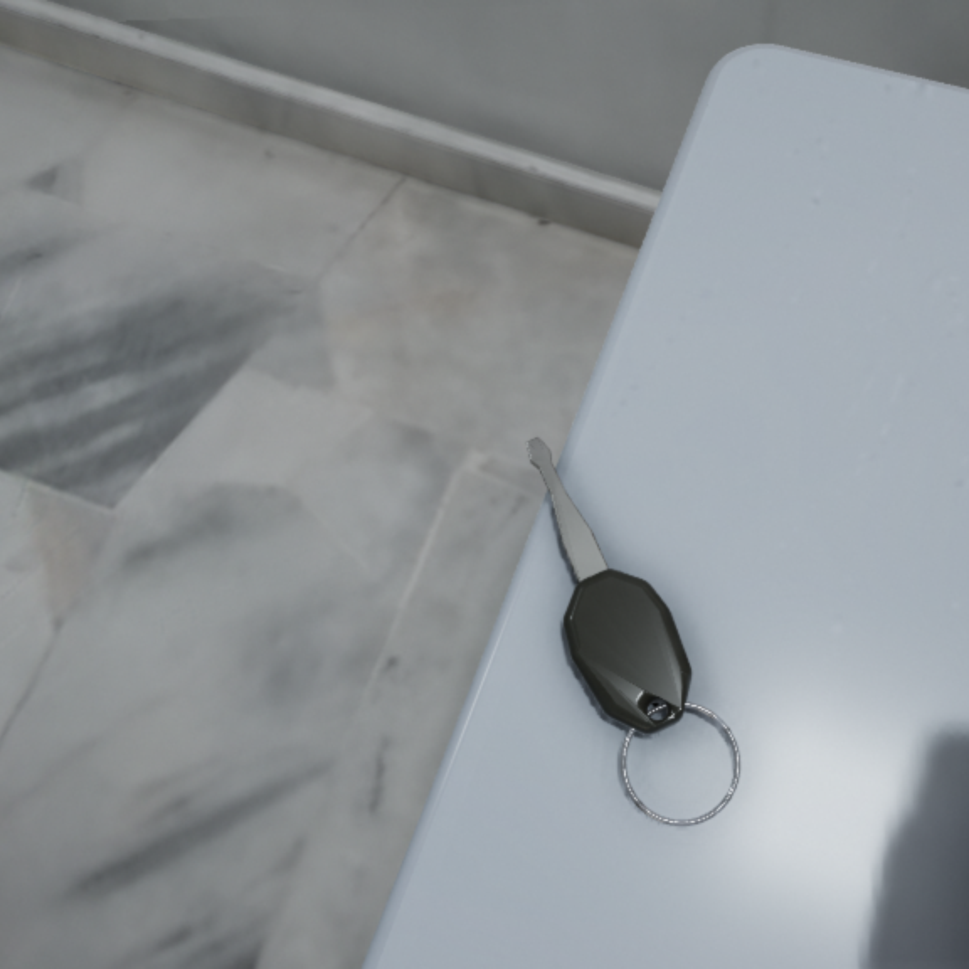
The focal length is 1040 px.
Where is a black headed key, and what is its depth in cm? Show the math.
Location: (608, 648)
Opposite edges: (570, 654), (667, 605)
Apparent span = √((667 − 570)² + (654 − 605)²) = 109 px
True span ≈ 2.9 cm
Distance from the camera = focal length × true span ÷ apparent span = 1040 × 2.9 ÷ 109 = 27.7 cm
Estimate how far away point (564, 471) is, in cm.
30.7
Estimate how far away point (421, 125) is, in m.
1.187
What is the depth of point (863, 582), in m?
0.293
